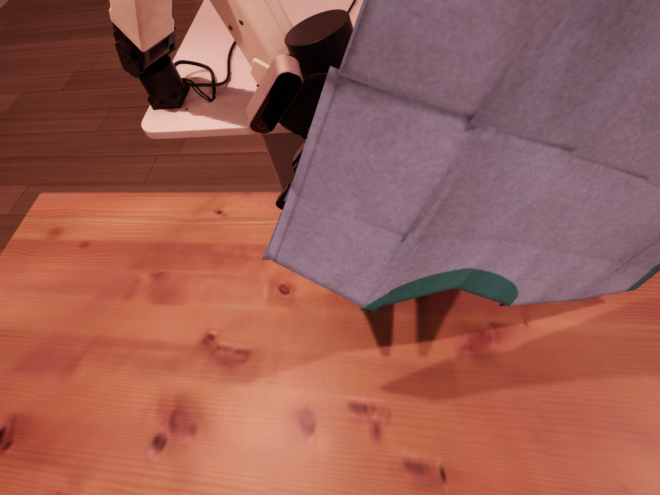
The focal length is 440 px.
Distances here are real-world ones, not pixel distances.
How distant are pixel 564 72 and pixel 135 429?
0.487 metres

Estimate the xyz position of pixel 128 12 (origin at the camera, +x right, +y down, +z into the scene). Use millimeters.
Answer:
(-253, -296, 551)

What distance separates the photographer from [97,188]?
1817mm

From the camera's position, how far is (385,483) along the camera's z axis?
0.395m

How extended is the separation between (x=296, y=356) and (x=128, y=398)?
7.51 inches

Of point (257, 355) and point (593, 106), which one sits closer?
point (593, 106)

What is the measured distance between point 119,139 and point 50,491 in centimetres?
183.6

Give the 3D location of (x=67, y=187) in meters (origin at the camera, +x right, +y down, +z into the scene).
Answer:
(-1.107, -0.251, 1.849)

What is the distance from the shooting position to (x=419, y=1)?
0.178 meters

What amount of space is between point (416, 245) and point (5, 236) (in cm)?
198.9

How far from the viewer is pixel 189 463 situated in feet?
1.415

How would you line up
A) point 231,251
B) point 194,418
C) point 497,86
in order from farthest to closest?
point 231,251 → point 194,418 → point 497,86

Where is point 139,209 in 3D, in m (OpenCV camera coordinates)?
(-0.279, -0.056, 0.643)

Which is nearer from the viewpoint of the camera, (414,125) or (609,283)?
(414,125)

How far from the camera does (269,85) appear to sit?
355 mm

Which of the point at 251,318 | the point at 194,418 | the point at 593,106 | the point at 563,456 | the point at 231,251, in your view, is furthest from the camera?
the point at 231,251

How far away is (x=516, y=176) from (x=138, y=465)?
436mm

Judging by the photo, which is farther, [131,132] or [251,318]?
[131,132]

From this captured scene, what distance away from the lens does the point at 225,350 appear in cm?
49.3

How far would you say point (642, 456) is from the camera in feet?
1.232

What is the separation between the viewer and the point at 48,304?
57.1 centimetres

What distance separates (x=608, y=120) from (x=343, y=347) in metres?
0.325

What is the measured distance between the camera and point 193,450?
0.437m
